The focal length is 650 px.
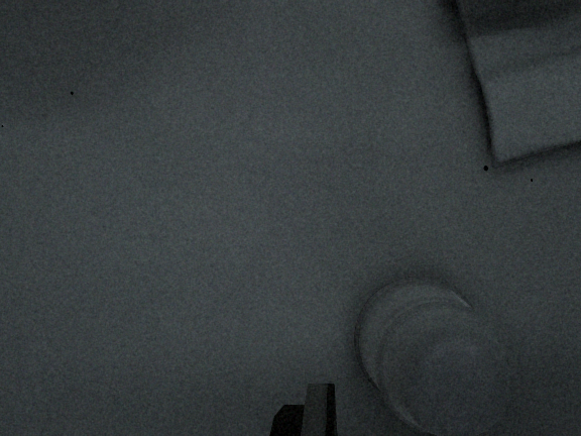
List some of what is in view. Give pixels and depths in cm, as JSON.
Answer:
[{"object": "white shaker", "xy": [423, 327], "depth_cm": 17.3}]

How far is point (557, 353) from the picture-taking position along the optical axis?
0.753 feet

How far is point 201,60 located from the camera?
240mm

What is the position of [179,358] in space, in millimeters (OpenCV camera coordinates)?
(-41, 51, 238)

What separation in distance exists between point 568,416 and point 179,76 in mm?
186

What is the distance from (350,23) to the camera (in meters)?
0.237

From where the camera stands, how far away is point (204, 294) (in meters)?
0.238

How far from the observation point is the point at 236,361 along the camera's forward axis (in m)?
0.237

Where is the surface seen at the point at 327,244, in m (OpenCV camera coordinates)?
(0.013, 0.010, 0.236)

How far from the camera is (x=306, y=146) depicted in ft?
0.778

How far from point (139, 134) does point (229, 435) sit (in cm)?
11.5

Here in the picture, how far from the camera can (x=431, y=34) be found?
0.235 meters

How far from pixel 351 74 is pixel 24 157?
125mm

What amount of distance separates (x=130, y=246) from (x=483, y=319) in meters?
0.128

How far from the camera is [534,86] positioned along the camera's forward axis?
0.223 m
